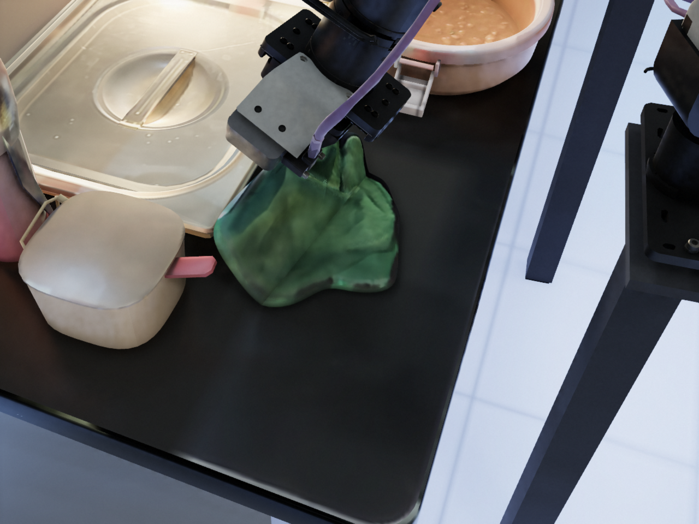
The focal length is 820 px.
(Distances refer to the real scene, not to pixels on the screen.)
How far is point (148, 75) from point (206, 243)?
237 millimetres

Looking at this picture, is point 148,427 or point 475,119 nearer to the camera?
point 148,427

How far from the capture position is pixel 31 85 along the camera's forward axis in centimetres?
79.4

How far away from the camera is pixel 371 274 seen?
674 millimetres

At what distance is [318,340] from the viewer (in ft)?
2.082

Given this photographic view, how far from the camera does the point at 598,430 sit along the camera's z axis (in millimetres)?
993

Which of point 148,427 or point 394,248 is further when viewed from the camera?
point 394,248

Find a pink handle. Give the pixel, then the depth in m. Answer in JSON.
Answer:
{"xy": [206, 266], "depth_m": 0.593}

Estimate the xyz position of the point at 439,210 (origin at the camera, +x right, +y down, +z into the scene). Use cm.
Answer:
(8.0, -4.5, 73.3)

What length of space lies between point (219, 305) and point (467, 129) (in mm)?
316

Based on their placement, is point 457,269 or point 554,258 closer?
point 457,269

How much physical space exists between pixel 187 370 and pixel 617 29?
3.151ft

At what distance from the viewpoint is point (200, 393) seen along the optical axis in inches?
23.59

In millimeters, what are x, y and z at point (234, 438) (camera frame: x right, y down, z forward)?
(-80, 124, 577)

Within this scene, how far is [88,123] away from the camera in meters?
0.768

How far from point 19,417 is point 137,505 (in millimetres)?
309

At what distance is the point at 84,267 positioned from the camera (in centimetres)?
58.6

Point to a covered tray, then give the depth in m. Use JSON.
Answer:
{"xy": [107, 179], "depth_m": 0.714}

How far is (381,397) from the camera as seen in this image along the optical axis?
0.604m

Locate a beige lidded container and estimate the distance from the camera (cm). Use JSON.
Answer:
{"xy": [150, 310], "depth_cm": 59.9}
